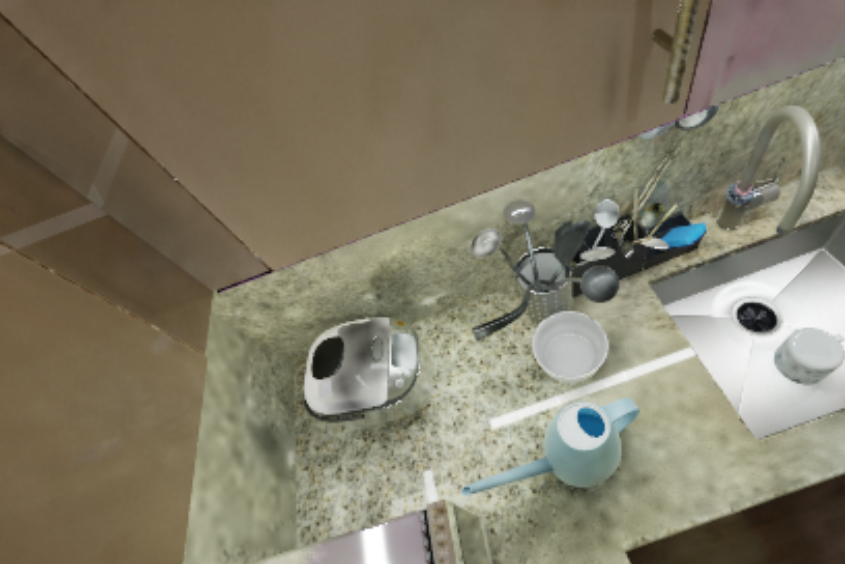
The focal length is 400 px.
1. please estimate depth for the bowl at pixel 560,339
91.7 cm
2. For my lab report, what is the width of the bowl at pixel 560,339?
15.4 cm
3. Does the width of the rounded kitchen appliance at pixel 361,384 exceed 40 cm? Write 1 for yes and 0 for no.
0
